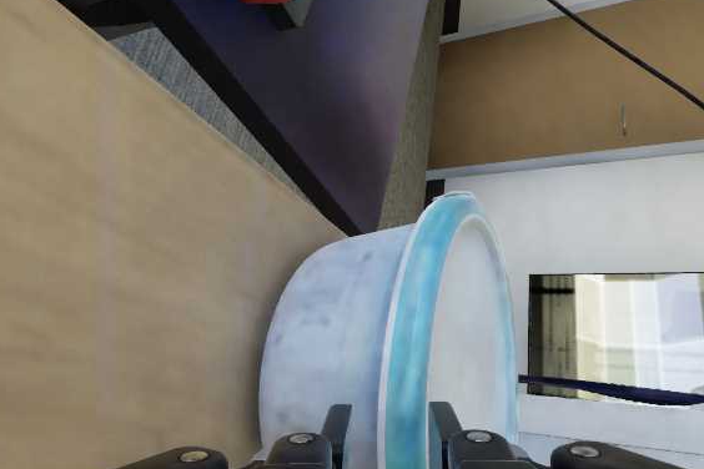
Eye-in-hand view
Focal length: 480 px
How far off is the surface at [350, 220] from the fingertips in each gripper direction in cm?
2.4 to the left, 8.8 up, 19.3 forward

The surface at [157, 287]: how far in front of the fingers, along the direction the hand points in cm?
1.7

Up or down, and how much, to bring the fingers in line with the surface at [212, 186] in the wrist camera picture in cm?
8.0 up

Ignoring left-right and up-down, how far ahead of the fingers along the gripper's axis is the surface at [212, 186] in cm?
3.7

